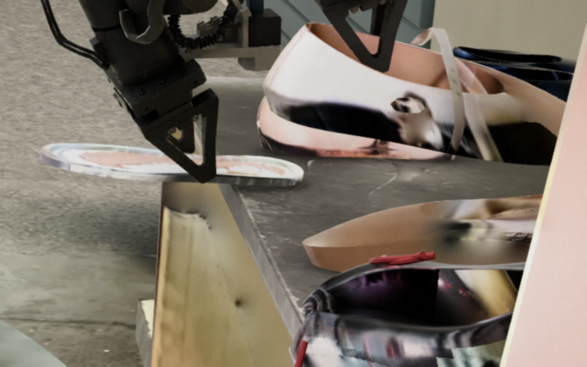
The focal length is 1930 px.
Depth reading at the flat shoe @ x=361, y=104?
1.36 m

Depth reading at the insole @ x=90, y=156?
1.60 m

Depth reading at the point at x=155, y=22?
1.49 m

